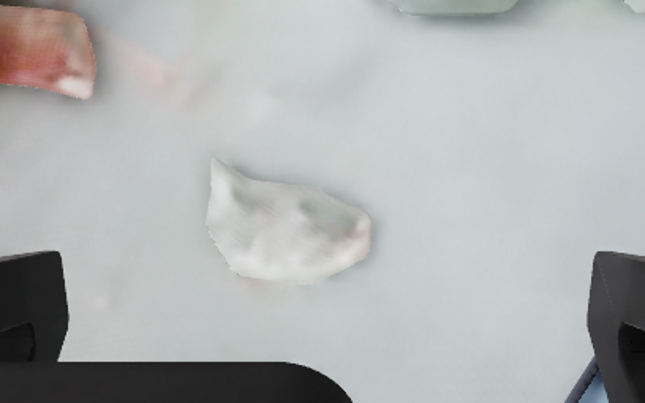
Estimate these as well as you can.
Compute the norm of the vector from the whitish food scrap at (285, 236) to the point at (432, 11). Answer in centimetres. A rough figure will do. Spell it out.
Nine centimetres.
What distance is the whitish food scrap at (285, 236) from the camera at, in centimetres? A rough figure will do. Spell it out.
Twenty-six centimetres.
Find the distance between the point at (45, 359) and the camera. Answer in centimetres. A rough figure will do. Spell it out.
Thirteen centimetres.
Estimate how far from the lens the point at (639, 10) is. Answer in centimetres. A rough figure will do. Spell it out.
Twenty-seven centimetres.
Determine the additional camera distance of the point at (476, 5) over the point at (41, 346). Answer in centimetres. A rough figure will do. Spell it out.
Thirteen centimetres.
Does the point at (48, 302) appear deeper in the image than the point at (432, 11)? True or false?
False.
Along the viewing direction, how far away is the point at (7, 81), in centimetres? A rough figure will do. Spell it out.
Twenty-six centimetres.
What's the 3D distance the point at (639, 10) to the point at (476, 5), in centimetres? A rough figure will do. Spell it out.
Six centimetres.
